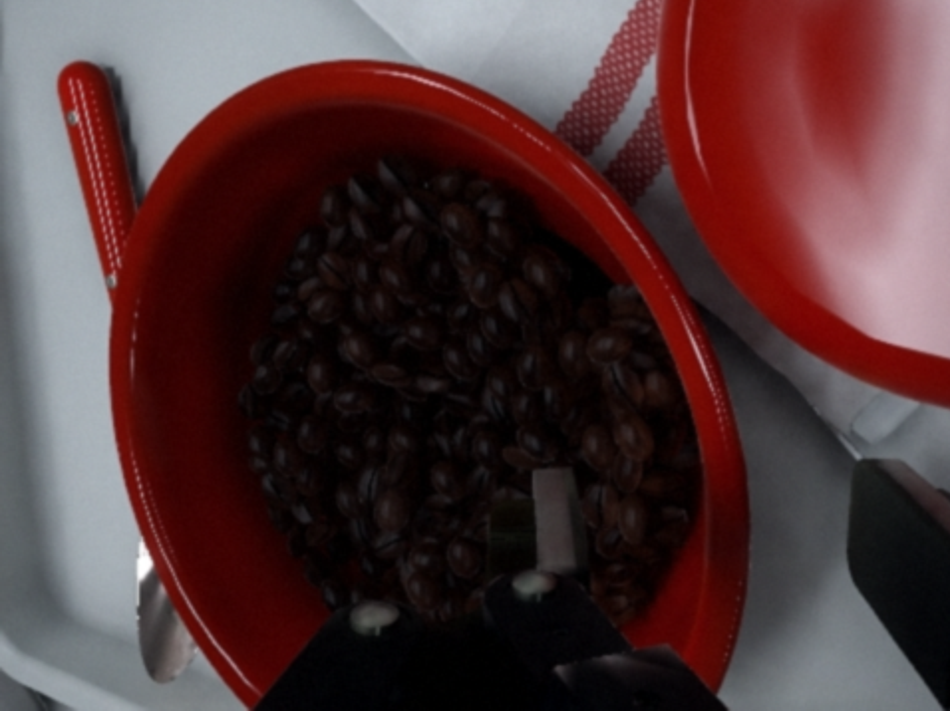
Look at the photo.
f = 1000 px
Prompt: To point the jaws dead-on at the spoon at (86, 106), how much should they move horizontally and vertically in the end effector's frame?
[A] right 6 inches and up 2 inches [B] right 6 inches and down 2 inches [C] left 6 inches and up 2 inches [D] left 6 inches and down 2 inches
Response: C

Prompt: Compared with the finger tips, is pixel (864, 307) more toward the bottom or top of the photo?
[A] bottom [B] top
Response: B

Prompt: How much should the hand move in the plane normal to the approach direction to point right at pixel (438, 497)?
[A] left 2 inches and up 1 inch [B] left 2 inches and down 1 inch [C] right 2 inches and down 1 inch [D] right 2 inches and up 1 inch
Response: B

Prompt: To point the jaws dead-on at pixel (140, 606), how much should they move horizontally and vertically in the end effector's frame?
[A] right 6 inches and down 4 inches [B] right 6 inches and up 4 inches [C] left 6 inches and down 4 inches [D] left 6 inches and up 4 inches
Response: C

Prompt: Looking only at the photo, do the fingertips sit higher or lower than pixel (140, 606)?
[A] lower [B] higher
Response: B

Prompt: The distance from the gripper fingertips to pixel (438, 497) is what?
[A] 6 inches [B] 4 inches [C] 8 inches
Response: B

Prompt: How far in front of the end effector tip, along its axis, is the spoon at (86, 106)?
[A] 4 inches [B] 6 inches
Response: B

